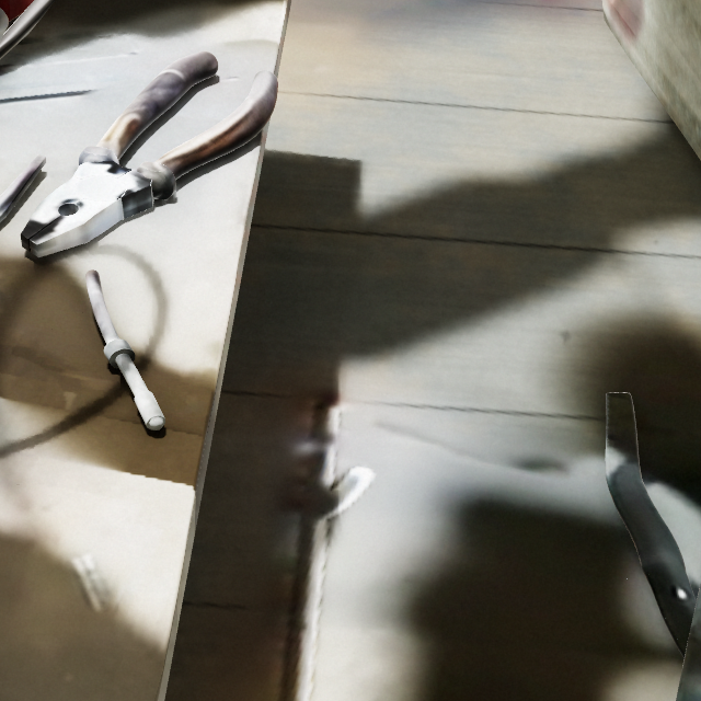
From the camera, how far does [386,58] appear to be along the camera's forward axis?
1.507m

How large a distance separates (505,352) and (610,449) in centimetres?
11.4

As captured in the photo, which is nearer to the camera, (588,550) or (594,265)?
(588,550)

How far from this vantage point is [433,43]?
1.535 metres

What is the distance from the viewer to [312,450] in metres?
1.118

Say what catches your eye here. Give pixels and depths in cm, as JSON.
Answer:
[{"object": "brown handled pliers", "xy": [80, 220], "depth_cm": 83.0}, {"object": "dark flat metal bar", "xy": [664, 576], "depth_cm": 103.3}]

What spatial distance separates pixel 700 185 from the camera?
1387 millimetres

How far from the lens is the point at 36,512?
698mm

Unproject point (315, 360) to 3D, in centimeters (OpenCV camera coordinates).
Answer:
(-2.1, 0.6, 118.8)

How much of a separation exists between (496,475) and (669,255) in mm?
271

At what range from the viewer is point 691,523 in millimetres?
1092

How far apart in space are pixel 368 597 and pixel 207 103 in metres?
0.271

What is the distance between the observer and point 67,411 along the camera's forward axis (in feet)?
2.444

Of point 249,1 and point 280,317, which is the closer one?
point 249,1

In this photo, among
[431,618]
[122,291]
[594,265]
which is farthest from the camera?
[594,265]

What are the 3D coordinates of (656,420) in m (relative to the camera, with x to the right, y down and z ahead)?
(0.180, 0.041, 1.166)

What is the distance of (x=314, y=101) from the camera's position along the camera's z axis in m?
1.442

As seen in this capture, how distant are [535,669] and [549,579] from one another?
6.9 cm
